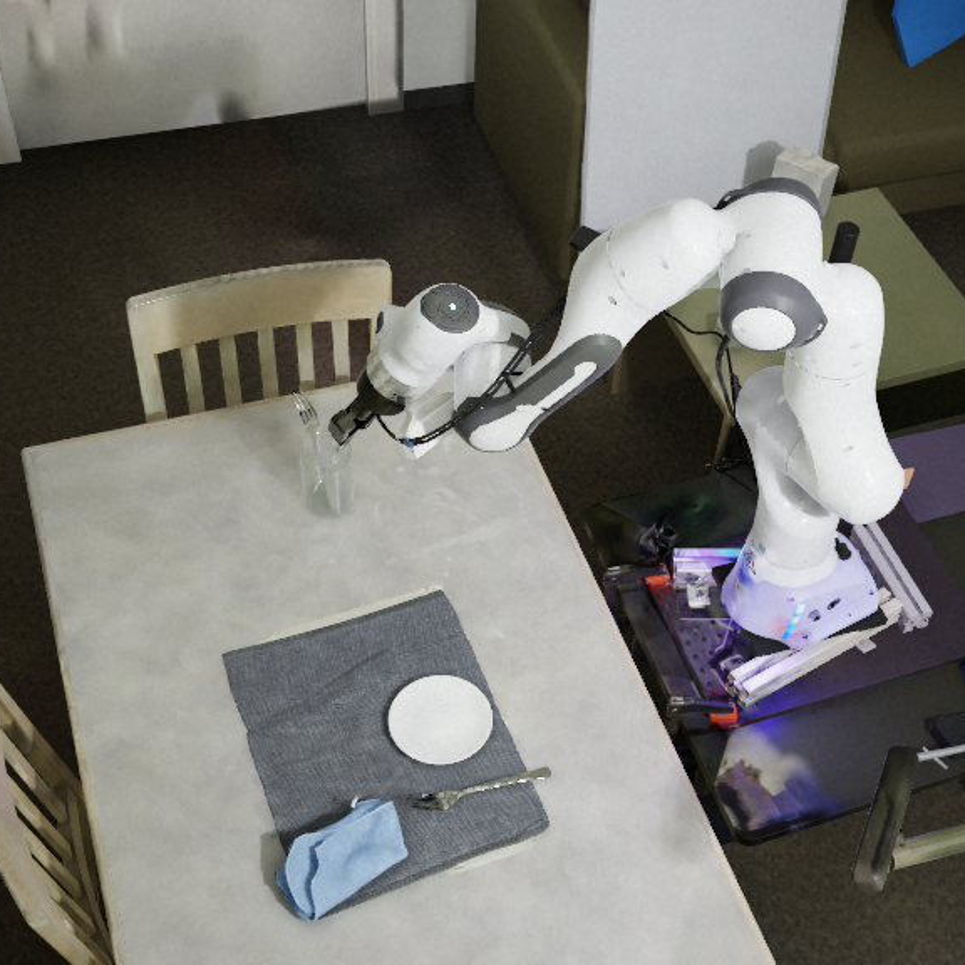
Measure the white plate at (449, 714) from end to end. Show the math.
Physical size ≈ 13.9 cm
Edges: (389, 719), (492, 719)
Size in pixels = 492 - 389 = 103 px
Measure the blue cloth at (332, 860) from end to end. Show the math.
Physical size ≈ 16.5 cm
Edges: (284, 894), (396, 816)
Size in pixels = √((396 - 284)² + (894 - 816)²) = 136 px
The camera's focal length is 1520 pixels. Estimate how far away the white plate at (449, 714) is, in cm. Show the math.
Distance = focal length × physical size / size in pixels = 1520 × 13.9 / 103 = 205.1 cm
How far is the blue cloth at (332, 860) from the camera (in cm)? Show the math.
Distance = focal length × physical size / size in pixels = 1520 × 16.5 / 136 = 184.4 cm
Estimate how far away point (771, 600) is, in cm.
210.5
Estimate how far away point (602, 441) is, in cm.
344.9
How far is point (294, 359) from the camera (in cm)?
353.1
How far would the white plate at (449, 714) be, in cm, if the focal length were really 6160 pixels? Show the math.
Distance = focal length × physical size / size in pixels = 6160 × 13.9 / 103 = 831.3 cm
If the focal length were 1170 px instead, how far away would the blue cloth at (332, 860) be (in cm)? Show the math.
Distance = focal length × physical size / size in pixels = 1170 × 16.5 / 136 = 141.9 cm
